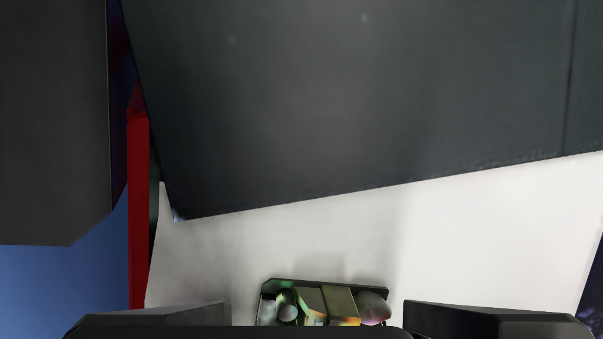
Laterally, the surface at (x=404, y=229) lies away from the gripper tips by 32 mm right.
Laterally, the surface at (x=547, y=237) lies away from the gripper tips by 88 mm right.
Laterally, the surface at (x=465, y=285) lies away from the gripper tips by 58 mm right.
